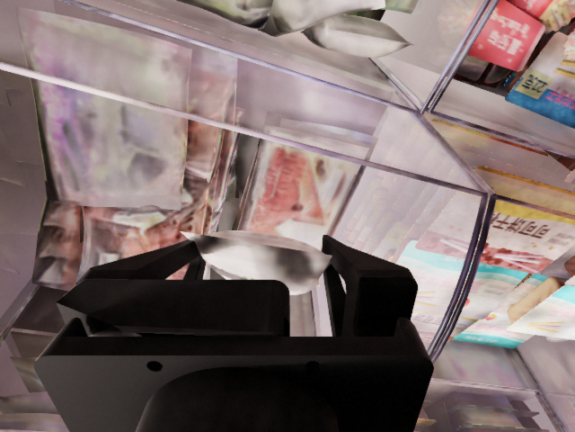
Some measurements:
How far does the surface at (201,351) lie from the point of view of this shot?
7.8 centimeters

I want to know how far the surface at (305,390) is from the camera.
8.0 centimeters

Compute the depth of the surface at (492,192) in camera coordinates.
16.7 centimeters

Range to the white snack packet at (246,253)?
15.7 centimeters

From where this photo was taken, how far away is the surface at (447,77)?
21.7 centimeters

